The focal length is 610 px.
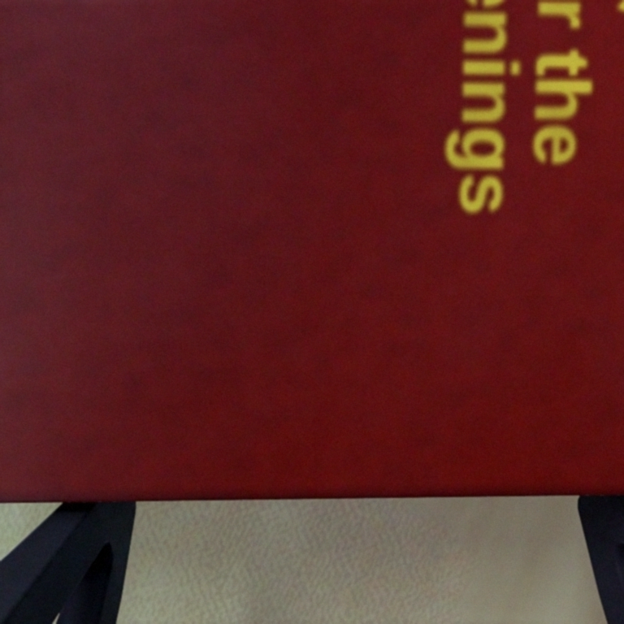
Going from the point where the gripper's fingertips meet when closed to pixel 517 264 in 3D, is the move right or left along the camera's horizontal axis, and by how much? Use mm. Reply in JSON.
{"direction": "right", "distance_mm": 22}

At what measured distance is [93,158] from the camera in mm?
89

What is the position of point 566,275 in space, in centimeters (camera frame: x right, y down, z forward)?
(3.9, -0.6, 9.3)

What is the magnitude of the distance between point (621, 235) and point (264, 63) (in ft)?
0.195

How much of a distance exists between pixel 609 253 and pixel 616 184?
0.010 metres

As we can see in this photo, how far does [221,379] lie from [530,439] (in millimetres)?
49

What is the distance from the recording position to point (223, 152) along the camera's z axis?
9.0cm

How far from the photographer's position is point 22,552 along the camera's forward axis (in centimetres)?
8.6

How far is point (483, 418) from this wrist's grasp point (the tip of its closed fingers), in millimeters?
36

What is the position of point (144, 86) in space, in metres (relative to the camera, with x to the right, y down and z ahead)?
(-0.024, -0.033, 0.088)

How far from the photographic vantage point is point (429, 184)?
0.091 m

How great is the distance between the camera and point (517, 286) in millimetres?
93

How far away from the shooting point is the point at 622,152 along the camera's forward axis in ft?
0.300

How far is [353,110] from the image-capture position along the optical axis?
0.090 metres

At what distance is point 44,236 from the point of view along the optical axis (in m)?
0.090

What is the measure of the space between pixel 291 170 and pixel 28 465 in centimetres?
6.0

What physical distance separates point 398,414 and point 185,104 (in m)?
0.056

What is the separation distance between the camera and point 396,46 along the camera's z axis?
8.9cm

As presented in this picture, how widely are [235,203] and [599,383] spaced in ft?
0.205

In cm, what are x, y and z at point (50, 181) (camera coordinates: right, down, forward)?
(-3.8, -1.9, 8.9)

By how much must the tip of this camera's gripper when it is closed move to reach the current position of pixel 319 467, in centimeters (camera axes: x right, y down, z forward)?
(-0.8, -0.9, -2.6)
